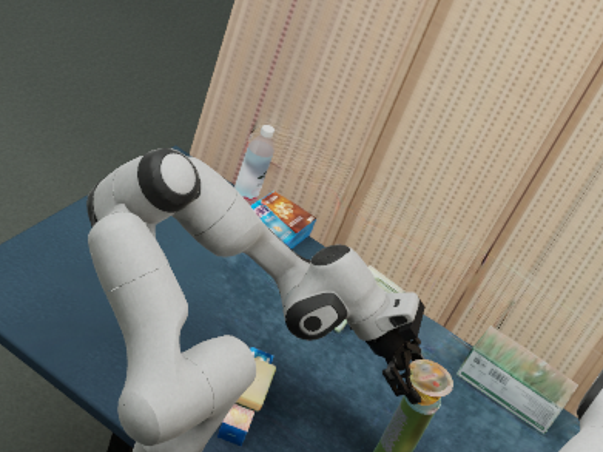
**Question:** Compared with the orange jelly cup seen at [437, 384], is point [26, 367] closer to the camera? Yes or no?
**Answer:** No.

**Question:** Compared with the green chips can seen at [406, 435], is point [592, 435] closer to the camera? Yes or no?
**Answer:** Yes.

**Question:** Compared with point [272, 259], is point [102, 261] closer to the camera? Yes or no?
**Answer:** Yes.

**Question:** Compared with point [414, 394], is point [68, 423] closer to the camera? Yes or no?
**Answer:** No.

